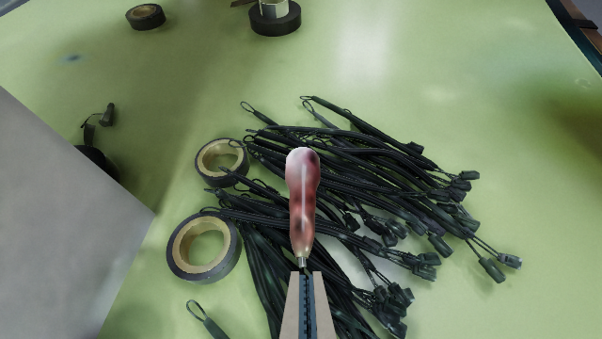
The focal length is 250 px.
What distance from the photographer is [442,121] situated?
0.901 ft

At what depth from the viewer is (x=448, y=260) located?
195mm

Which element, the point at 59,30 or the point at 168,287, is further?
the point at 59,30

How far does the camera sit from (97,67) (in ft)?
1.167

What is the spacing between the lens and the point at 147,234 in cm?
21.6

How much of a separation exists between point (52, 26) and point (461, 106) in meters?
0.642

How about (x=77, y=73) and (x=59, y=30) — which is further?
(x=59, y=30)

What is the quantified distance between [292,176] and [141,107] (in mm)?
247

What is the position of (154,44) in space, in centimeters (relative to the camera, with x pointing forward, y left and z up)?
(38.3, 22.2, 18.9)

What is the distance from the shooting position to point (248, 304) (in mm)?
183

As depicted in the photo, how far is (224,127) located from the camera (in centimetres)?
28.2

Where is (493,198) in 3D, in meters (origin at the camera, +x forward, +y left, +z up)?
(0.223, -0.170, -0.025)

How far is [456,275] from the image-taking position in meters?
0.189

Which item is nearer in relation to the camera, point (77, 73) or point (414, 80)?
point (414, 80)

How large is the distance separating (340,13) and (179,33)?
26.1 centimetres

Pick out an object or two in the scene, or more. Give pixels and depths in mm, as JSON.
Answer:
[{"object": "tape roll", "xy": [224, 259], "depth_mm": 184}]

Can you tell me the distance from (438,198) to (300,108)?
174 mm

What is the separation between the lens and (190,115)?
29.5cm
